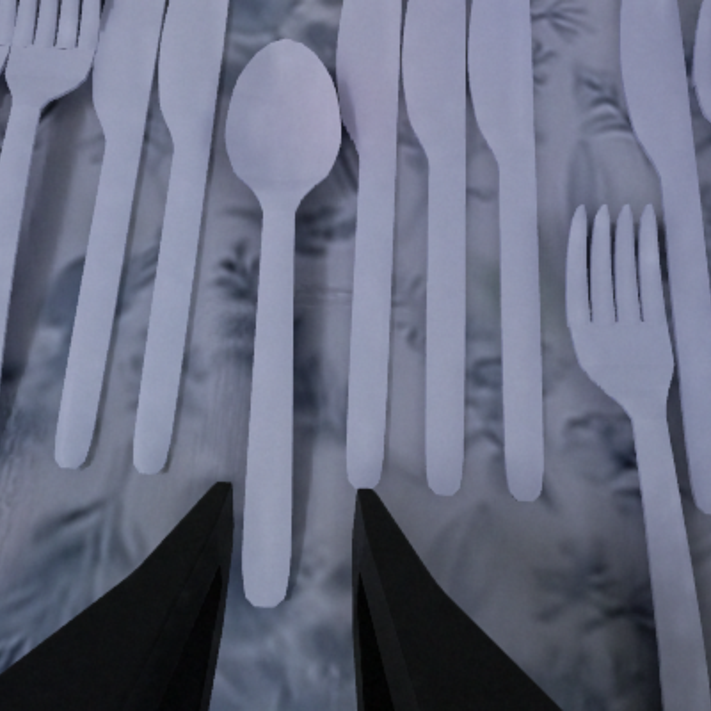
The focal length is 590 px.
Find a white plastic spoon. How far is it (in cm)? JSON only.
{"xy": [297, 98], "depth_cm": 17.2}
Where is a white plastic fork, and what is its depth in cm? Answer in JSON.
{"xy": [644, 351], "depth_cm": 15.4}
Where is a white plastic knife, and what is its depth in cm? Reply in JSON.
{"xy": [447, 340], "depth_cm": 15.6}
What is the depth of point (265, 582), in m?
0.140
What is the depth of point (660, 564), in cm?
13.5
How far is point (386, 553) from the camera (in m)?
0.084
